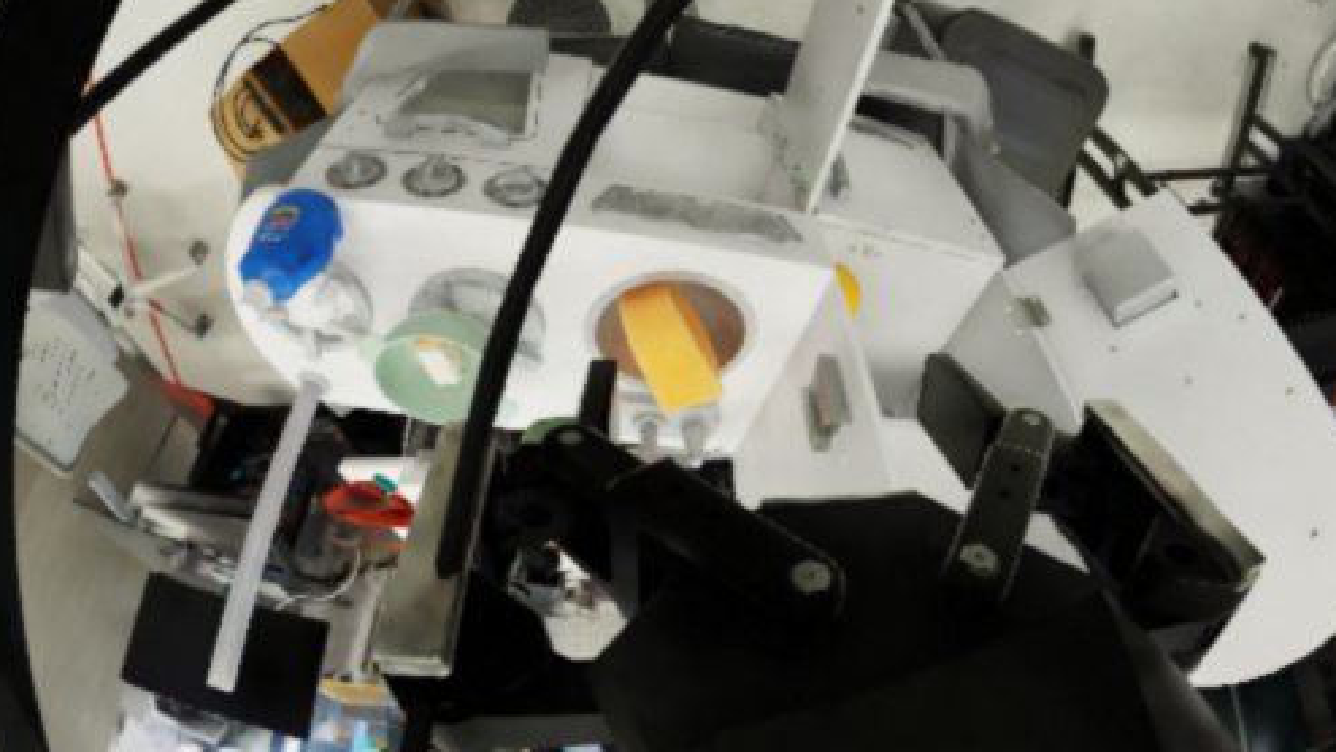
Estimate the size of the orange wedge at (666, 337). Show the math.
Actual size ≈ 11.8 cm
Opposite edges: (645, 284), (694, 405)
Size in the image = sqrt((694 - 645)^2 + (405 - 284)^2) = 131 px
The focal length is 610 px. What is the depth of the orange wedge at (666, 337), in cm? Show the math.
Depth = focal length * actual size / size in the image = 610 * 11.8 / 131 = 54.9 cm
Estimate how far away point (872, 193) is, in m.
0.630
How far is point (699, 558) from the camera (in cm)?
8.2
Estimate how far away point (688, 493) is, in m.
0.091
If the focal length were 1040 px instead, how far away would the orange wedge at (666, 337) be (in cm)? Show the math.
Depth = focal length * actual size / size in the image = 1040 * 11.8 / 131 = 93.7 cm
